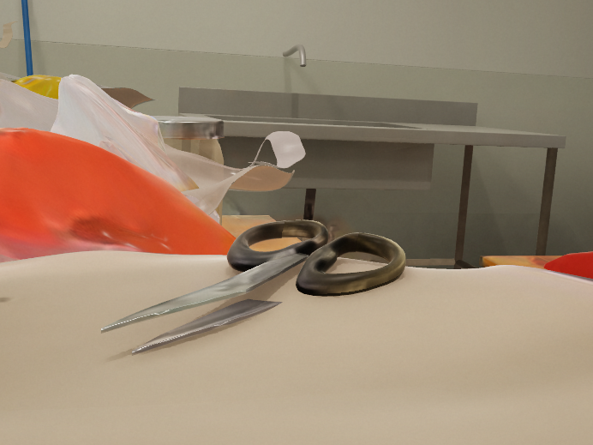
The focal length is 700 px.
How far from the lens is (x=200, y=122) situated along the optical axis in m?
0.821

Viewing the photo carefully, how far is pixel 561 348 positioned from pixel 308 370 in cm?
7.1

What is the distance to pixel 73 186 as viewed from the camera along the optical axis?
39.5 centimetres

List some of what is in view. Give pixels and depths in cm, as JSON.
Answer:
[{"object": "scissors", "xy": [324, 255], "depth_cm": 26.1}]

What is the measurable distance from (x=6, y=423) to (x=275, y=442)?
0.183 ft

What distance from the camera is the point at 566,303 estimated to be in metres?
0.223

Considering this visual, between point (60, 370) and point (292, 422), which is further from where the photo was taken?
point (60, 370)

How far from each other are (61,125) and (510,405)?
1.313 ft

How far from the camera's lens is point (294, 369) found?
0.193 metres

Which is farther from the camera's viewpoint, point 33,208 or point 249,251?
point 33,208

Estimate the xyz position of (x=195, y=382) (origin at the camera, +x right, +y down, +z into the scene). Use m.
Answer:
(-0.026, 0.041, 0.182)

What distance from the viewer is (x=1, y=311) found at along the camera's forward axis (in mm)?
221

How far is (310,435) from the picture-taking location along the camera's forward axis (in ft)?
0.463

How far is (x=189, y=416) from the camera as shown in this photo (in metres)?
0.155

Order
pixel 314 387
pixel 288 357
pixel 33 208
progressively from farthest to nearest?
pixel 33 208 > pixel 288 357 > pixel 314 387

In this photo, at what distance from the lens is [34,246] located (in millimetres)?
381

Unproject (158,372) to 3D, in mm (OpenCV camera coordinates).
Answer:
(-37, 40, 189)

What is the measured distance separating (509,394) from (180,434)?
7.9 centimetres
